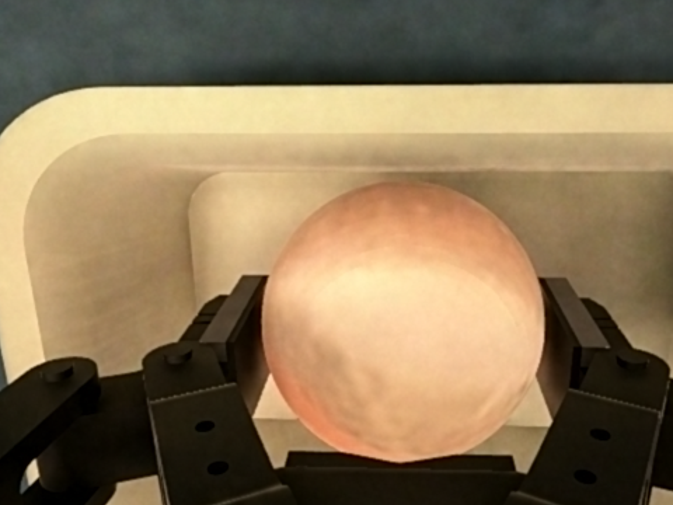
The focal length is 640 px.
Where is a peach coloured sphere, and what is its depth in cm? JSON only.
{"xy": [391, 345], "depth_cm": 11.7}
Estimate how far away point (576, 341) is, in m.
0.117
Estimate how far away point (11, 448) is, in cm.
8.7
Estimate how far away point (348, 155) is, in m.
0.131
